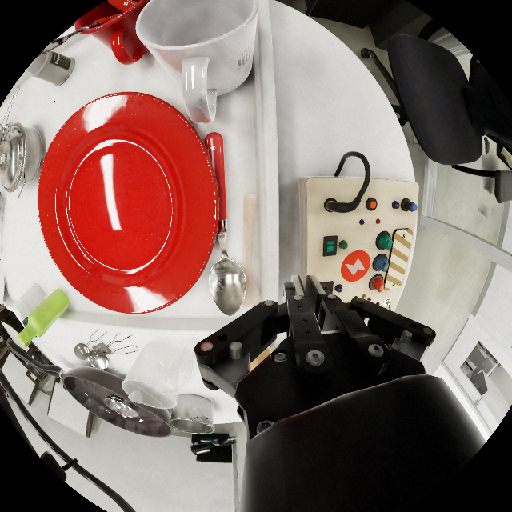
* **forward distance from the fingertips along the gripper's pointing direction to the red plate @ (106, 231):** 3.5 cm.
* **the wooden spoon @ (250, 210) forward separation from fingertips along the gripper's pointing direction:** 5.4 cm.
* **axial distance tip to the surface at (93, 317):** 3.2 cm.
* **sideways and up-down TCP shift to the wooden spoon @ (250, 210):** Left 4.6 cm and up 5.7 cm.
* **fingertips nearer the surface at (293, 90) or the surface at (156, 272):** The surface at (156, 272).
* **the red plate @ (106, 231) vert. offset from the gripper's centerline, wrist cam:** Up 4.4 cm.
